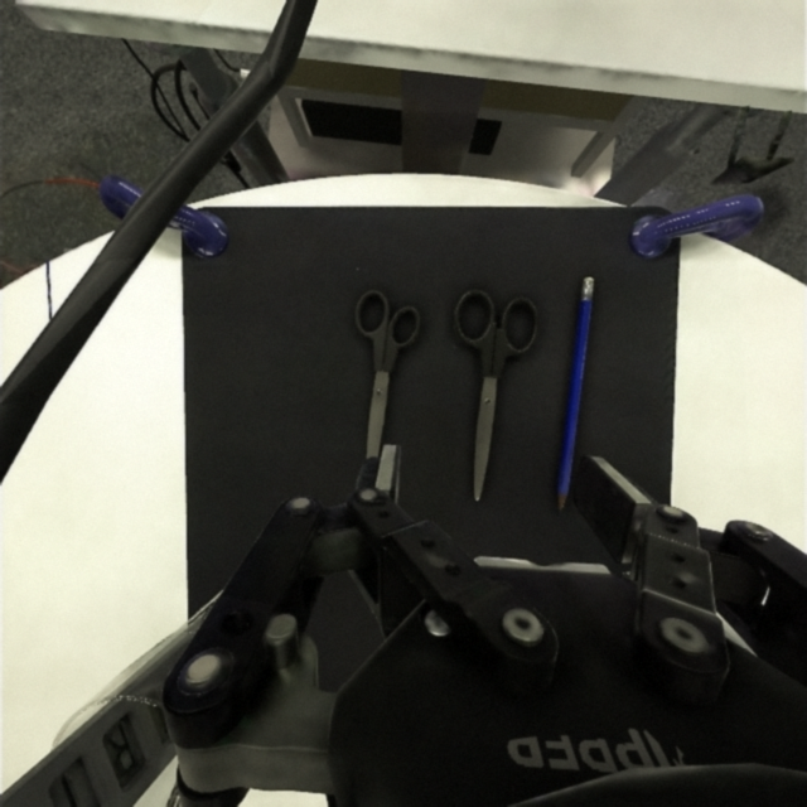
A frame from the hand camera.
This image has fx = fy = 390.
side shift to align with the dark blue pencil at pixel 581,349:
Right: 91 mm
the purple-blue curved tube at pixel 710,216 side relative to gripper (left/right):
Right
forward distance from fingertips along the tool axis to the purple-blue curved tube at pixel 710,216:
141 mm
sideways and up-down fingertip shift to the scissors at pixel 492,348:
Right: 26 mm / up: 27 mm
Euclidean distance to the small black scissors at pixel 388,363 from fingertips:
141 mm
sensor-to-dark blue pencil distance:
282 mm
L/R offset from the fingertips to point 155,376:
Left: 230 mm
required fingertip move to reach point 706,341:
Right: 188 mm / up: 31 mm / forward: 149 mm
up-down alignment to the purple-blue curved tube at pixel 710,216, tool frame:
Up: 115 mm
